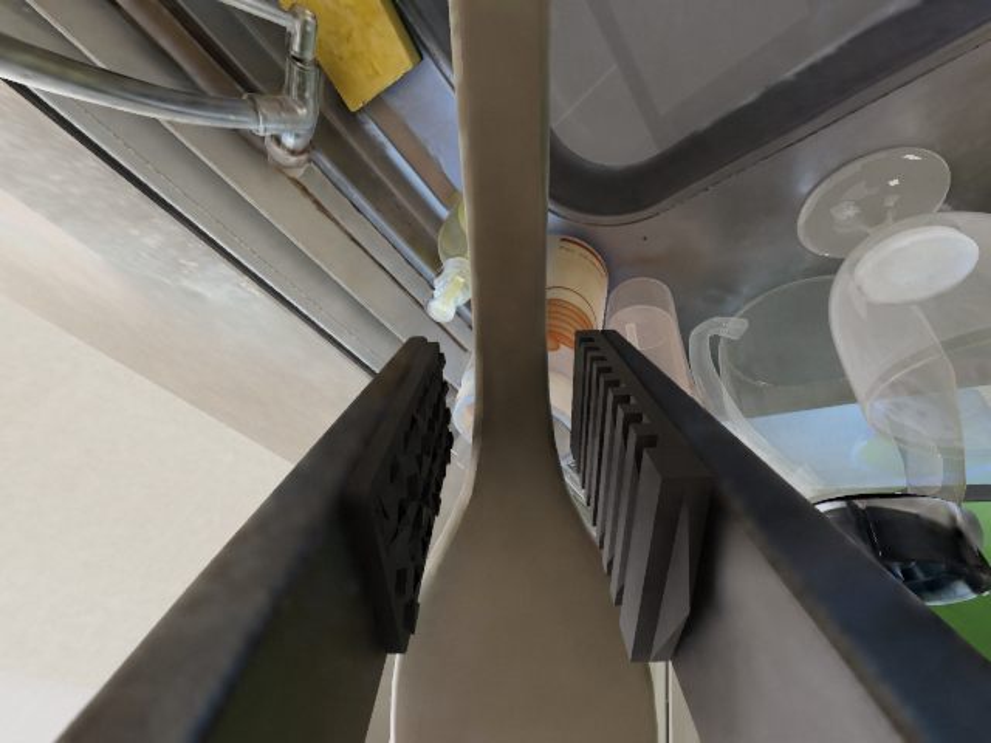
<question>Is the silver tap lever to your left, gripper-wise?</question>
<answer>Yep.</answer>
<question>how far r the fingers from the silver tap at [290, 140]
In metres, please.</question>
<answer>0.318 meters.</answer>
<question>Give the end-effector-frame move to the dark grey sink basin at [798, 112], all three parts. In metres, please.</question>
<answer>Right 0.202 meters, up 0.091 meters, forward 0.251 meters.</answer>
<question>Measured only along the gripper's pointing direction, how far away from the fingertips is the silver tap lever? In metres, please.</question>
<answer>0.230 meters.</answer>
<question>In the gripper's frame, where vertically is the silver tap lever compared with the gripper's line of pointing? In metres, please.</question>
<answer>Up 0.125 meters.</answer>
